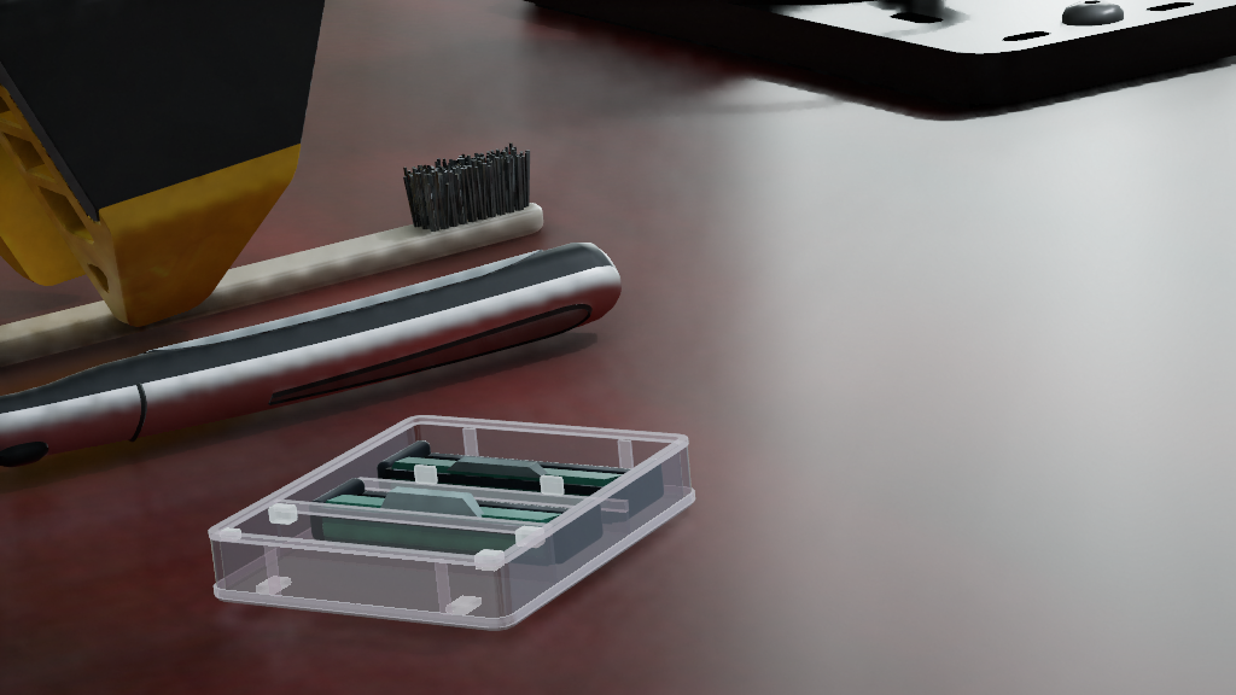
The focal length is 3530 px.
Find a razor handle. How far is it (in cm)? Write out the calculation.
Position in the image: (565, 291)
Edge pixels: (295, 315), (317, 398)
Size in pixels = √((317 - 295)² + (398 - 315)²) = 86 px
Actual size ≈ 1.3 cm
Depth = focal length · actual size / size in pixels = 3530 · 1.3 / 86 = 53.4 cm
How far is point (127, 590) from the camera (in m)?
0.45
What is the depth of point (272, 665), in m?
0.42
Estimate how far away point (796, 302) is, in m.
0.56
